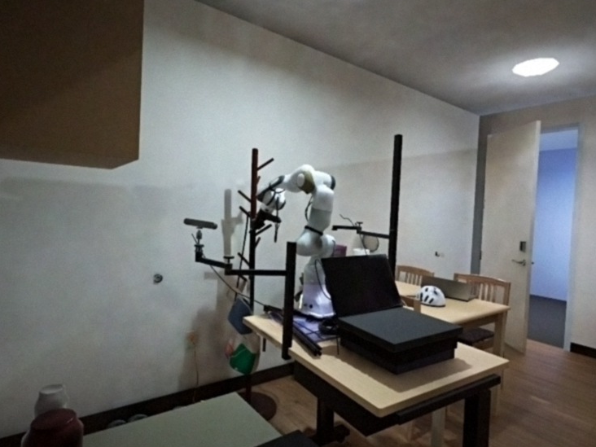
### I want to know how far the tote bag @ [247, 362] is from the camera. No need to be exact.
2.2 m

### I want to know how far the blue bag @ [237, 308] is from the camera. No need to be exact.
2.3 m

### I want to know how far the white helmet @ [436, 300] is from the camera. No need to be exact.
2.4 m

### I want to know how far point [252, 2] is from the camera. No need to be exact.
2.3 m

### I want to know how far the laptop @ [364, 295] is from the camera. No need to be exact.
1.5 m

### I want to know how far point [212, 391] is from the camera. No need to be exact.
2.6 m

